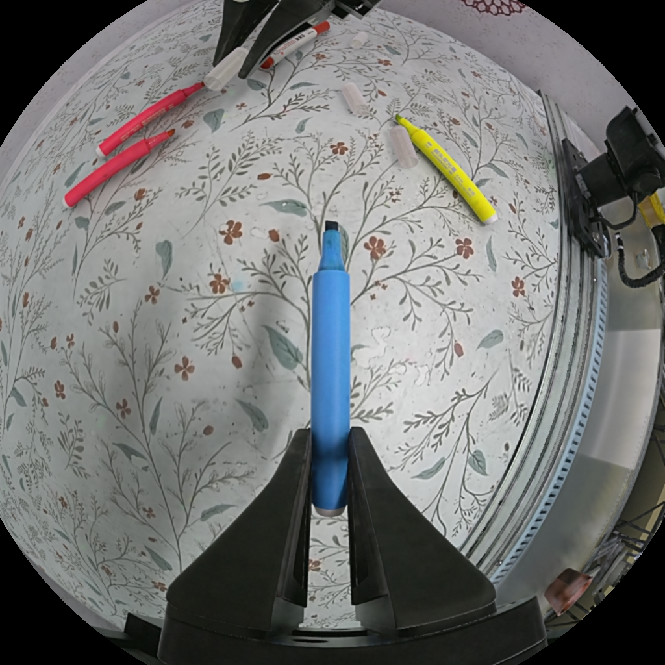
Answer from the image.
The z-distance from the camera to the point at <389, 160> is 17 cm.
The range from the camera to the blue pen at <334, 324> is 9 cm.
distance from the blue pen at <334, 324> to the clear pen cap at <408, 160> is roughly 17 cm
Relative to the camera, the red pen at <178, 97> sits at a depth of 14 cm.
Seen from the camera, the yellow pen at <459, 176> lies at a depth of 16 cm.
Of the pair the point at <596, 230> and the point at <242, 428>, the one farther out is the point at <596, 230>.
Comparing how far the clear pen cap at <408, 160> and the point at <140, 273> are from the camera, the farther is the clear pen cap at <408, 160>.
